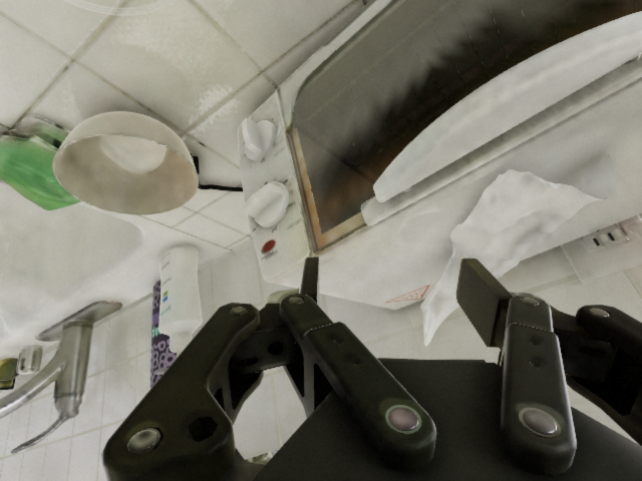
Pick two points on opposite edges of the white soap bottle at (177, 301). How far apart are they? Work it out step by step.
Physical span ≈ 6.2 cm
Edges: (160, 301), (199, 301)
Span in the image = 199 - 160 = 39 px
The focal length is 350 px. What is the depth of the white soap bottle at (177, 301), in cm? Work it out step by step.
Distance = focal length · physical span / span in the image = 350 · 6.2 / 39 = 55.6 cm
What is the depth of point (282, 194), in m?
0.285
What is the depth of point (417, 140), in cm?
18.5
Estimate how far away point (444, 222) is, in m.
0.251
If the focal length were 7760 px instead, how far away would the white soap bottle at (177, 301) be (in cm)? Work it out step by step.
Distance = focal length · physical span / span in the image = 7760 · 6.2 / 39 = 1233.6 cm
